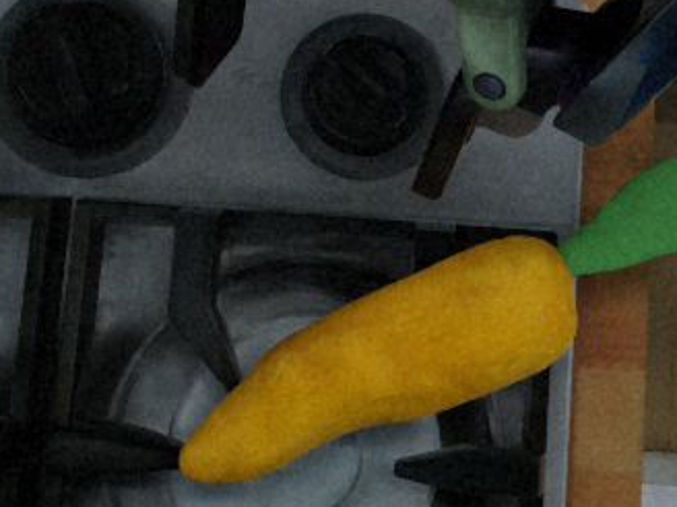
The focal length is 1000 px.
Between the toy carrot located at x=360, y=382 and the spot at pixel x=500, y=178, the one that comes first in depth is the toy carrot located at x=360, y=382.
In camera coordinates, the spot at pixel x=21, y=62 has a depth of 29 cm.
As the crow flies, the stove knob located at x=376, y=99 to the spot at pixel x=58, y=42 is 9 cm.
